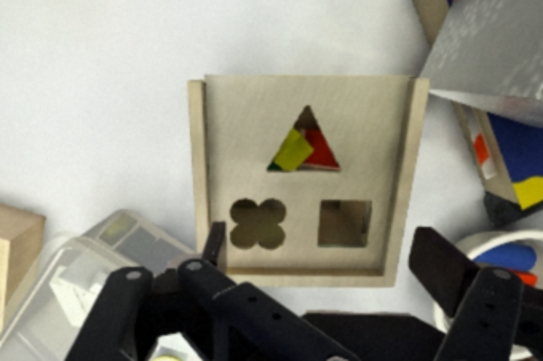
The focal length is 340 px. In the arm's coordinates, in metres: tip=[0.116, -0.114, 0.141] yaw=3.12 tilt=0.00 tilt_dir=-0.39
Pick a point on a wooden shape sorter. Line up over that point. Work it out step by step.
Wooden shape sorter: pixel (356, 214)
Going straight down, the gripper lands at: (298, 190)
Gap right in the picture: about 0.062 m
Gap up in the picture: about -0.042 m
Picture right, in the arm's axes = (cos(yaw), sin(yaw)) = (cos(3.12), sin(3.12)) = (-1.000, 0.022)
Picture up, in the arm's axes = (-sin(yaw), cos(yaw)) = (-0.022, -1.000)
Move = gap right * picture right + gap up * picture up = 0.062 * (-1.000, 0.022) + (-0.042) * (-0.022, -1.000) = (-0.061, 0.043) m
Goal = tip + move = (0.116, -0.114) + (-0.061, 0.043) = (0.055, -0.071) m
Distance to move = sqrt((-0.061)^2 + 0.043^2) = 0.075 m
Lined up already (within 0.02 m)? 0.075 >= 0.02, so no
